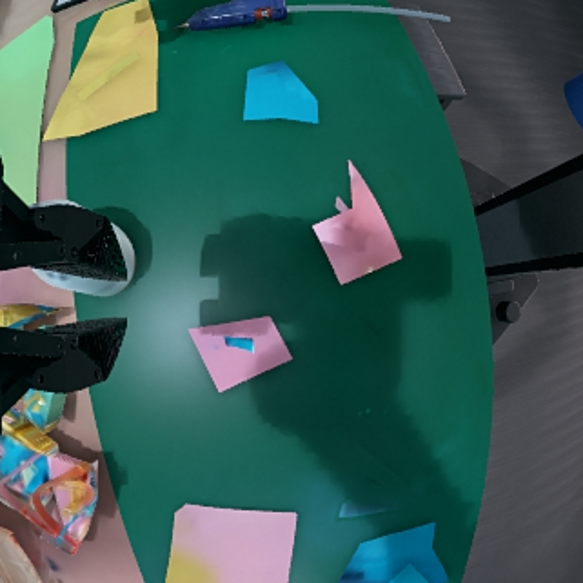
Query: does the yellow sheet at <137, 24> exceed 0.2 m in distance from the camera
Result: Yes
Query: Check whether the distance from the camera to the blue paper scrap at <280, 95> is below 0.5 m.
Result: Yes
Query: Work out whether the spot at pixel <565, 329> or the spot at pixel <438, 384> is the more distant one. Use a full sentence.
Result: Between the spot at pixel <438, 384> and the spot at pixel <565, 329>, the one that lies farther from the camera is the spot at pixel <565, 329>.
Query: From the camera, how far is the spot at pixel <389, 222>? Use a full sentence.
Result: From the viewpoint of this photo, the spot at pixel <389, 222> is 0.288 m away.
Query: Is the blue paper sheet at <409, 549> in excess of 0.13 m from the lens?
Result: Yes
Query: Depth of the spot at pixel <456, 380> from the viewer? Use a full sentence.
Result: The spot at pixel <456, 380> has a depth from the camera of 0.286 m.
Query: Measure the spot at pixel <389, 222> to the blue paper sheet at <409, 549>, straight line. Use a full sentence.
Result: In the real scene, the spot at pixel <389, 222> and the blue paper sheet at <409, 549> are separated by 0.337 m, point to point.
